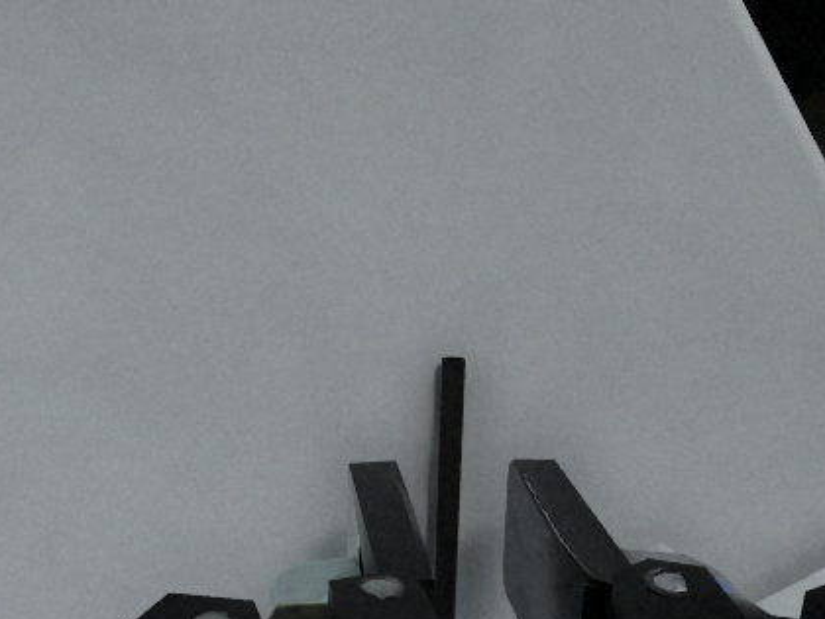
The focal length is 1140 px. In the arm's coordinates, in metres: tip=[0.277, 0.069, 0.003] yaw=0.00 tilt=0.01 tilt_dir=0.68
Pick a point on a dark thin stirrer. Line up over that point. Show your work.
Dark thin stirrer: at (444, 594)
Where the gripper would land: (426, 480)
Gap right in the picture ~ 0.003 m
Gap up in the picture ~ -0.018 m
Picture right, in the arm's axes = (cos(yaw), sin(yaw)) = (cos(0.00), sin(0.00)) = (1.000, 0.000)
Picture up, in the arm's axes = (-sin(yaw), cos(yaw)) = (0.000, 1.000)
Move = gap right * picture right + gap up * picture up = 0.003 * (1.000, 0.000) + (-0.018) * (0.000, 1.000) = (0.003, -0.018) m
Target = tip + move = (0.277, 0.069) + (0.003, -0.018) = (0.280, 0.051) m
Distance to move = sqrt(0.003**2 + (-0.018)**2) = 0.018 m
Lined up before the move (within 0.02 m)? 0.018 < 0.02, so yes
